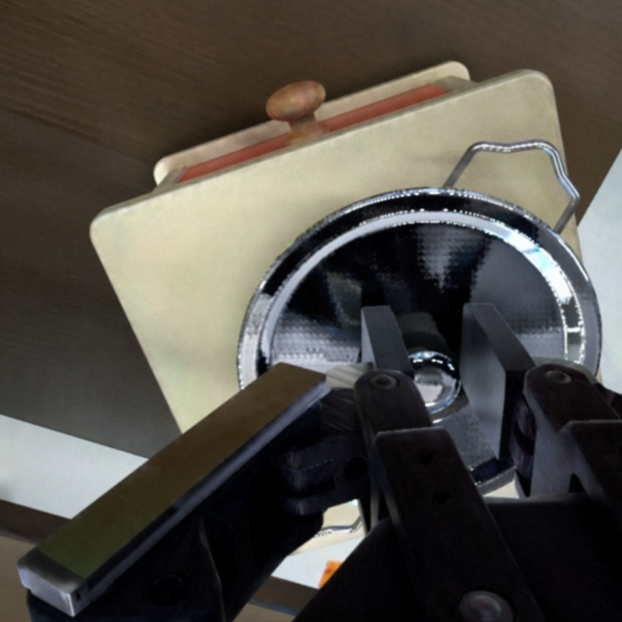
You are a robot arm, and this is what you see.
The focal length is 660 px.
[INFO] Euclidean distance the surface at <471, 109> to the silver pot at <537, 144> (centimeters): 3.0
[INFO] Euclidean distance the surface at <349, 104> to the surface at <519, 531> (centimeters): 23.5
[INFO] Euclidean distance the surface at <232, 264> to the surface at <262, 371> (centimeters): 4.7
[INFO] Euclidean distance the surface at <104, 215> to the surface at <242, 194> (centimeters): 4.4
[INFO] distance to the surface at <349, 104> minus distance to the surface at <104, 215> (centimeters): 8.5
[INFO] viewer distance to the silver pot at <537, 144> (centimeters): 17.3
[INFO] the surface at <471, 109> observed depth (centimeters): 19.5
